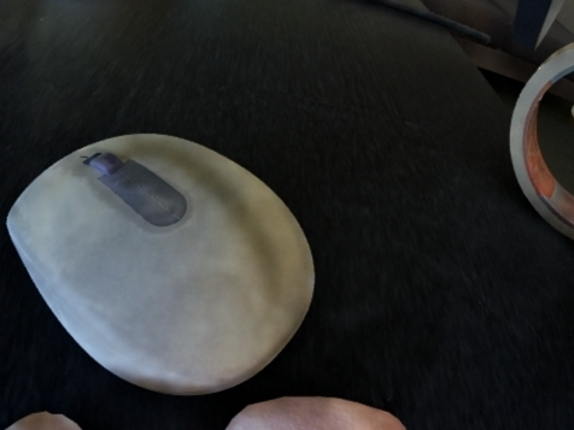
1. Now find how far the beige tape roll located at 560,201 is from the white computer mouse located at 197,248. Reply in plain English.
In the real scene, the white computer mouse located at 197,248 and the beige tape roll located at 560,201 are separated by 6.6 inches, point to point.
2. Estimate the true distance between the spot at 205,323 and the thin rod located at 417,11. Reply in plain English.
The estimated distance from the thin rod located at 417,11 to the spot at 205,323 is 12.8 inches.
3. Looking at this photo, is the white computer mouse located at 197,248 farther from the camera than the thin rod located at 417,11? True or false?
False.
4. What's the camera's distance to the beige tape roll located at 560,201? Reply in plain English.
The scene depth at the beige tape roll located at 560,201 is 6.3 inches.
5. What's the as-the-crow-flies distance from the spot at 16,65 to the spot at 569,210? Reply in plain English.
Going straight from the spot at 16,65 to the spot at 569,210 covers 11.6 inches.
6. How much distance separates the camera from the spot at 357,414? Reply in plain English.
In this image, the depth of the spot at 357,414 is roughly 2.9 inches.
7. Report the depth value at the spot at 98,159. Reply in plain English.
The z-distance from the camera to the spot at 98,159 is 3.8 inches.
